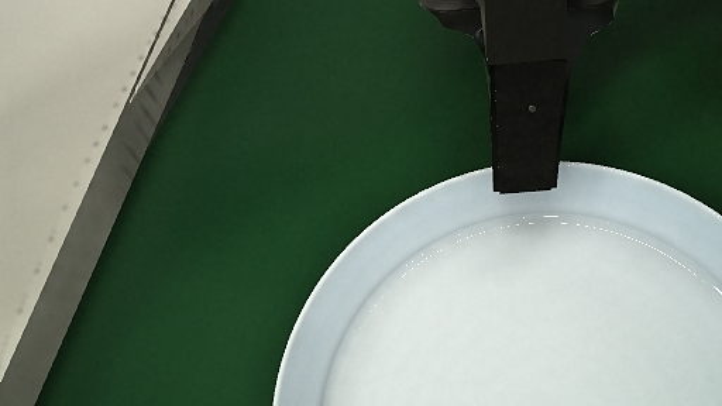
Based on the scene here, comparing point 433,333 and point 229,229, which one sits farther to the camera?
point 229,229

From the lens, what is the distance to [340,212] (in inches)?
15.88

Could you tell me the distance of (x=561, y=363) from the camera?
36.7 centimetres

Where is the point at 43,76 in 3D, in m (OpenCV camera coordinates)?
(-0.117, -0.046, 0.400)

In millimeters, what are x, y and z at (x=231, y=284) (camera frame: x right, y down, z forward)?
(-47, 30, 400)

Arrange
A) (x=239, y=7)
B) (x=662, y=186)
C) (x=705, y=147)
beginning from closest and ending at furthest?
(x=662, y=186), (x=705, y=147), (x=239, y=7)

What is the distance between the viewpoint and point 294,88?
0.425 metres

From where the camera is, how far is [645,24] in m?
0.412

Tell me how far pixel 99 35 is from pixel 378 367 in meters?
0.159

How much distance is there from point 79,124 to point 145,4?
5.2cm

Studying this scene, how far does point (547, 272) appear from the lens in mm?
379

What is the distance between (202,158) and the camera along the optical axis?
420 millimetres

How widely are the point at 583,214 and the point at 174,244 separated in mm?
150

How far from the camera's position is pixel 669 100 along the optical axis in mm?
399

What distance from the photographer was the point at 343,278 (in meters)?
0.377

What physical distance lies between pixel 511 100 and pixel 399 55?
4.15 inches

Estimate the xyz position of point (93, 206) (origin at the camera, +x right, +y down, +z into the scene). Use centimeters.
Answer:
(-9.5, 0.1, 39.0)

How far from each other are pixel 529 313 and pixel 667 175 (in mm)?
72

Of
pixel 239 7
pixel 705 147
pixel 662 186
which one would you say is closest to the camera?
pixel 662 186

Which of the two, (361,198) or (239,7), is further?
(239,7)

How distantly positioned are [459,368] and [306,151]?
0.335 ft

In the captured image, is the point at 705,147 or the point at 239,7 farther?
the point at 239,7

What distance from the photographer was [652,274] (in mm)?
374
